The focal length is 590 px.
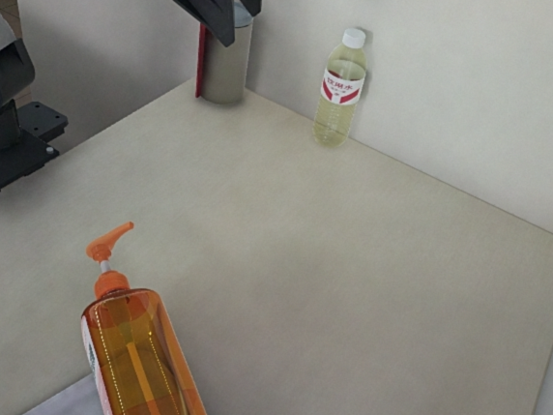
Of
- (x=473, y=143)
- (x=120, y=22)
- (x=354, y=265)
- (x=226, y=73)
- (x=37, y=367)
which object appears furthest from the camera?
(x=120, y=22)

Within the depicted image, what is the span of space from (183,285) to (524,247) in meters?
0.493

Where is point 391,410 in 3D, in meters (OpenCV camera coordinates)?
(0.122, 0.216, 0.629)

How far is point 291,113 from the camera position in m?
1.018

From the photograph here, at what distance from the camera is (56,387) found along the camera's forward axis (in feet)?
1.948

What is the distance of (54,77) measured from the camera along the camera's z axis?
1348 mm

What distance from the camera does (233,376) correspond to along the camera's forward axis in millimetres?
631

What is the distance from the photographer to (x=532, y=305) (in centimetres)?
77.1

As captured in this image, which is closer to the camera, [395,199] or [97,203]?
[97,203]

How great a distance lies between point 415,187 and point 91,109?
2.567 ft

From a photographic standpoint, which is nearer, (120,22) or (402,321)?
(402,321)

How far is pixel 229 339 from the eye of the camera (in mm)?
665

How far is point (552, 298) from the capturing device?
30.93 inches

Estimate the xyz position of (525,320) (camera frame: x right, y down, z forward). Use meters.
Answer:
(0.317, 0.144, 0.750)

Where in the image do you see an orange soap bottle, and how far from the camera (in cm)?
(131, 381), 50.2 cm

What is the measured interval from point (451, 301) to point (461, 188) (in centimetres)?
24.2

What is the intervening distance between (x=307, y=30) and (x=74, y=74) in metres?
0.616

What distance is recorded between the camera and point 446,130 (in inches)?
35.18
